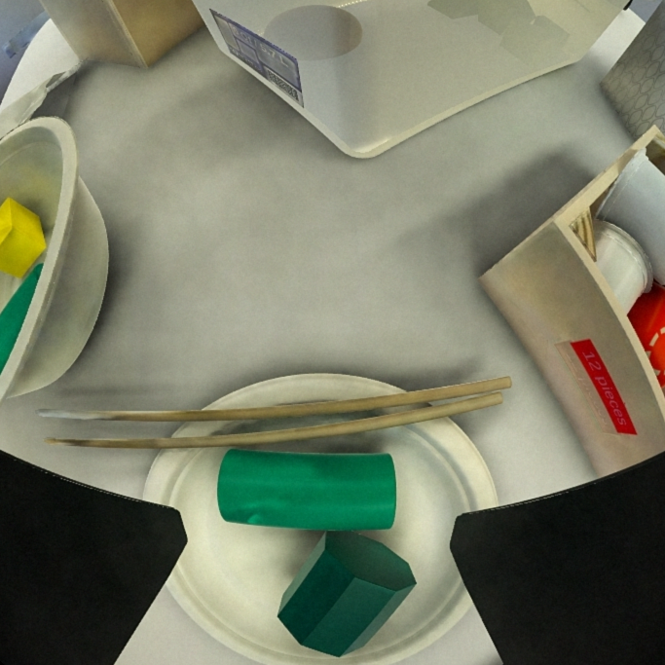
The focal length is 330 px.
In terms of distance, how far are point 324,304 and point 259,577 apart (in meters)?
0.129

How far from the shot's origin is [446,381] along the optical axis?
133 millimetres

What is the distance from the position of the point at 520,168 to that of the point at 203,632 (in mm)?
308

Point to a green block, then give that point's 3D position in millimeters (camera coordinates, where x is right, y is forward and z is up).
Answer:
[313,607], at (-7, 87, -95)

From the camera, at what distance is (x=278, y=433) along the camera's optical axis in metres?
0.110

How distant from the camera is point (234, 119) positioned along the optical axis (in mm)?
154

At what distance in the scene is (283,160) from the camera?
0.149 m

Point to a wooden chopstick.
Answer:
[145, 443]

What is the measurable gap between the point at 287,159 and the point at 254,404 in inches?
4.66

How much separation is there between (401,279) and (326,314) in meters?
0.036

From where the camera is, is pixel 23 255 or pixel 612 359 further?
pixel 23 255

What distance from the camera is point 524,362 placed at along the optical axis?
0.438 feet

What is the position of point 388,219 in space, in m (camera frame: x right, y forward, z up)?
(0.026, 0.144, 0.052)

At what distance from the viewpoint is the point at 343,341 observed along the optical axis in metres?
0.136

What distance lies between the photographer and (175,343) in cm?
13.7

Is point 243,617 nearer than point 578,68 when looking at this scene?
Yes

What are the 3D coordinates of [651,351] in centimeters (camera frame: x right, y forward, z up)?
(13.2, 9.1, -1.0)

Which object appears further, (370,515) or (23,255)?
(23,255)

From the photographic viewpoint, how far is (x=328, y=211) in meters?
0.145
